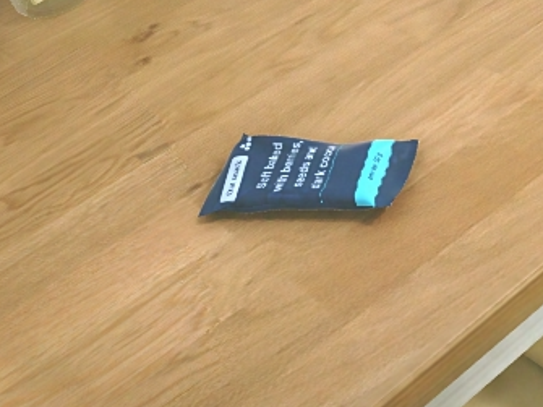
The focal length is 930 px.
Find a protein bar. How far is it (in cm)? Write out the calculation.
Location: (266, 179)
Edges: (218, 175), (411, 167)
Size in the image = sqrt((411 - 218)^2 + (175 - 167)^2) = 193 px
Physical size: about 11.2 cm
Distance from the camera = focal length * physical size / size in the image = 930 * 11.2 / 193 = 54.0 cm
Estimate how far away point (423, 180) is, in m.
0.53
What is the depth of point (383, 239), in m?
0.50
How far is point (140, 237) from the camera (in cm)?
53.9
